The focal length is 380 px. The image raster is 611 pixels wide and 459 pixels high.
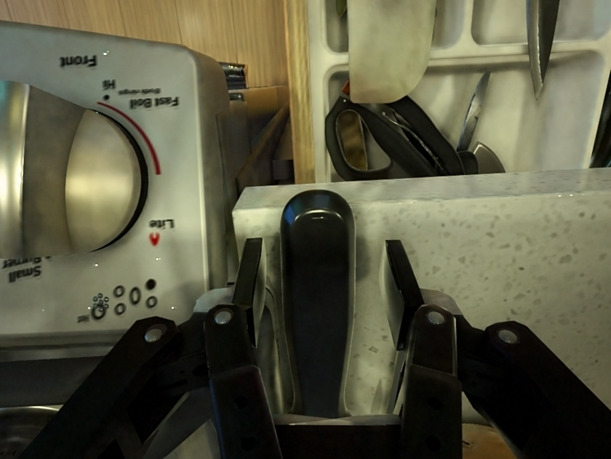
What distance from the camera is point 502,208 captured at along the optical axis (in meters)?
0.159

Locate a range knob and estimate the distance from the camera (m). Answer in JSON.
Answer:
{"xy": [39, 173], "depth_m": 0.110}

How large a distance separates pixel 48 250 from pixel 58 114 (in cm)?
4.3

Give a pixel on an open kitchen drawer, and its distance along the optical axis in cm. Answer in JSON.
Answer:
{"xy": [300, 126], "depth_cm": 21.3}

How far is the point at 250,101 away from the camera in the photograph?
0.264 meters

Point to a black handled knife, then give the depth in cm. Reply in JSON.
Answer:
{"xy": [307, 306], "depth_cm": 15.5}

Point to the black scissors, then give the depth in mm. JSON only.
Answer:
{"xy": [406, 161], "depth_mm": 261}

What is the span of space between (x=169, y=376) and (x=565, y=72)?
317 millimetres

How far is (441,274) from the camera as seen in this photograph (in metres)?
0.171

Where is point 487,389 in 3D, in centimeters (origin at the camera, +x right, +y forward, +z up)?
(5.2, 10.8, -4.6)

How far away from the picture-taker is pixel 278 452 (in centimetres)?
7.4

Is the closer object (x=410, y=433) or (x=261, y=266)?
(x=410, y=433)

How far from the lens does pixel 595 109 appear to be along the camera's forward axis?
0.820ft

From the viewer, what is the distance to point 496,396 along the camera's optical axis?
109 mm

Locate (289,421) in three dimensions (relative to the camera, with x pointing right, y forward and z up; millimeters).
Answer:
(-4, 87, -44)

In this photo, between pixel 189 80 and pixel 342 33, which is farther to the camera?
pixel 342 33

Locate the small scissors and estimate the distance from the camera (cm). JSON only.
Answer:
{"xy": [472, 119], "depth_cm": 27.7}

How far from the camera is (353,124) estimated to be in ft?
0.937

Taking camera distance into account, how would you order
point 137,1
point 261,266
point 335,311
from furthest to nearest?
point 137,1, point 335,311, point 261,266

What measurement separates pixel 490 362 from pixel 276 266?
0.093 metres

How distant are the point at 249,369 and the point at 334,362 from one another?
85 mm

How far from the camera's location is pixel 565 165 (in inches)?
10.95
